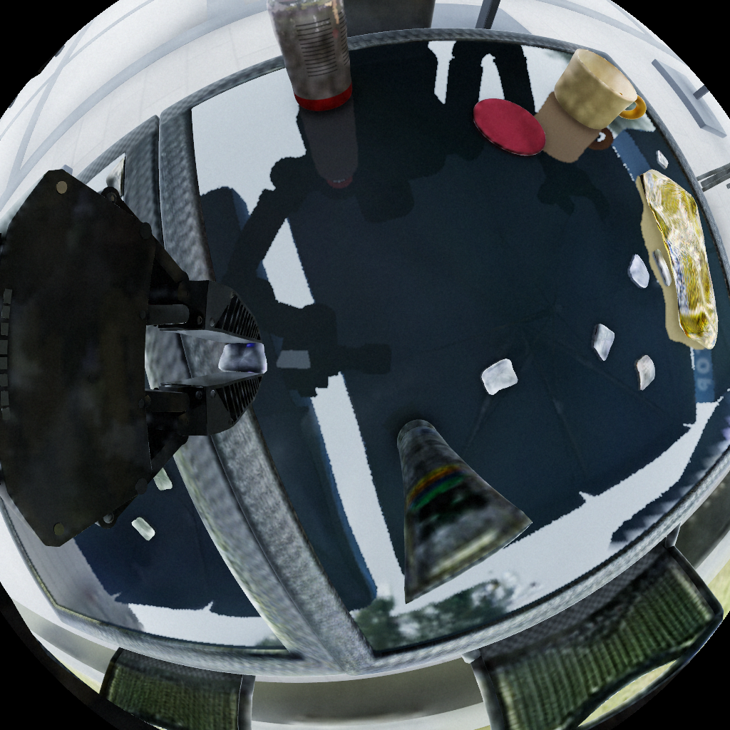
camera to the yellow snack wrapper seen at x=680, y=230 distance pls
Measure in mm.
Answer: Approximately 203 millimetres.
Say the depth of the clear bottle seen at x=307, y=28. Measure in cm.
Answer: 12.4 centimetres.
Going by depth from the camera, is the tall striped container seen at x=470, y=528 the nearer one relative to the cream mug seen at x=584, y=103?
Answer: Yes.
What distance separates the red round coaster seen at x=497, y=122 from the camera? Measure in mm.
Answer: Its depth is about 228 millimetres.
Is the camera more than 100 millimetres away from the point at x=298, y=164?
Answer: Yes.
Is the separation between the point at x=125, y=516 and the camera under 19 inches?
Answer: Yes.
